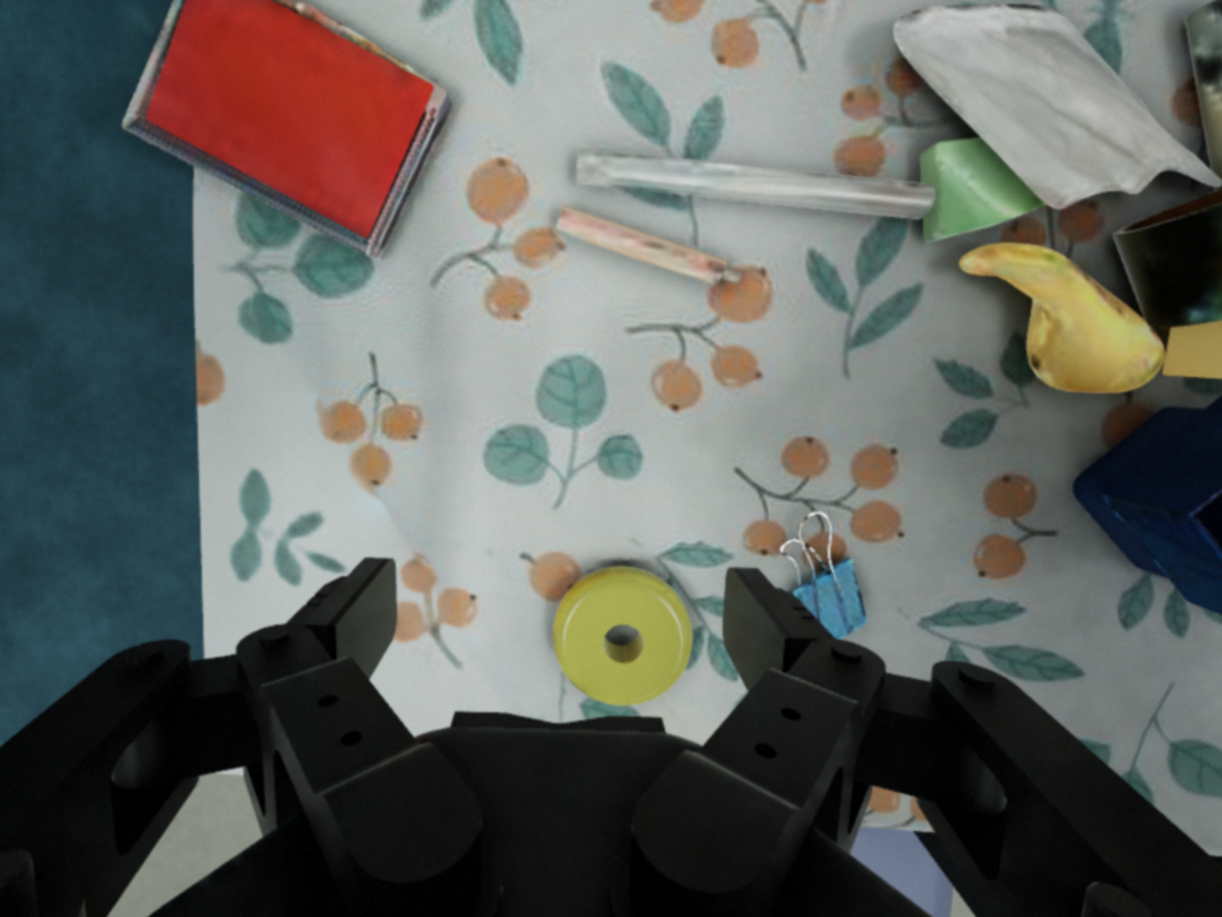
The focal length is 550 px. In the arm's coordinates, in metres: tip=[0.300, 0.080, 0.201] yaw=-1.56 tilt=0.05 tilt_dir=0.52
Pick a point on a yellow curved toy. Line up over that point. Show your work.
Yellow curved toy: pixel (1104, 345)
Spot straight below the gripper: (568, 493)
Gap right in the image ≈ 0.220 m
Gap up in the image ≈ 0.075 m
Image right, in the arm's axes = (cos(yaw), sin(yaw)) = (cos(-1.56), sin(-1.56)) = (0.011, -1.000)
Image up, in the arm's axes = (-sin(yaw), cos(yaw)) = (1.000, 0.011)
Move = gap right × image right + gap up × image up = 0.220 × (0.011, -1.000) + 0.075 × (1.000, 0.011) = (0.077, -0.219) m
Goal = tip + move = (0.300, 0.080) + (0.077, -0.219) = (0.377, -0.139) m
Distance to move = √(0.077² + (-0.219)²) = 0.232 m
Lined up before moving (within 0.02 m)? 0.232 ≥ 0.02, so no
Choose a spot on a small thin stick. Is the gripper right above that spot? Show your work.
Small thin stick: pixel (699, 268)
Spot straight below the gripper: (568, 493)
Gap right in the image ≈ 0.055 m
Gap up in the image ≈ 0.105 m
Image right, in the arm's axes = (cos(yaw), sin(yaw)) = (cos(-1.56), sin(-1.56)) = (0.011, -1.000)
Image up, in the arm's axes = (-sin(yaw), cos(yaw)) = (1.000, 0.011)
Move = gap right × image right + gap up × image up = 0.055 × (0.011, -1.000) + 0.105 × (1.000, 0.011) = (0.106, -0.054) m
Goal = tip + move = (0.300, 0.080) + (0.106, -0.054) = (0.406, 0.026) m
Distance to move = √(0.106² + (-0.054)²) = 0.119 m
Lined up (within 0.02 m)? 0.119 ≥ 0.02, so no
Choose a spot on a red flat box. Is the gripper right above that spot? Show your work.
Red flat box: pixel (335, 115)
Spot straight below the gripper: (568, 493)
Gap right in the image ≈ -0.105 m
Gap up in the image ≈ 0.168 m
Image right, in the arm's axes = (cos(yaw), sin(yaw)) = (cos(-1.56), sin(-1.56)) = (0.011, -1.000)
Image up, in the arm's axes = (-sin(yaw), cos(yaw)) = (1.000, 0.011)
Move = gap right × image right + gap up × image up = -0.105 × (0.011, -1.000) + 0.168 × (1.000, 0.011) = (0.167, 0.107) m
Goal = tip + move = (0.300, 0.080) + (0.167, 0.107) = (0.467, 0.187) m
Distance to move = √(0.167² + 0.107²) = 0.198 m
Lined up (within 0.02 m)? 0.198 ≥ 0.02, so no
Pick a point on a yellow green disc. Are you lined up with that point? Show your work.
Yellow green disc: pixel (615, 597)
Spot straight below the gripper: (568, 493)
Gap right in the image ≈ 0.023 m
Gap up in the image ≈ -0.043 m
Image right, in the arm's axes = (cos(yaw), sin(yaw)) = (cos(-1.56), sin(-1.56)) = (0.011, -1.000)
Image up, in the arm's axes = (-sin(yaw), cos(yaw)) = (1.000, 0.011)
Move = gap right × image right + gap up × image up = 0.023 × (0.011, -1.000) + (-0.043) × (1.000, 0.011) = (-0.043, -0.023) m
Goal = tip + move = (0.300, 0.080) + (-0.043, -0.023) = (0.257, 0.057) m
Distance to move = √((-0.043)² + (-0.023)²) = 0.049 m
Lined up (within 0.02 m)? 0.049 ≥ 0.02, so no
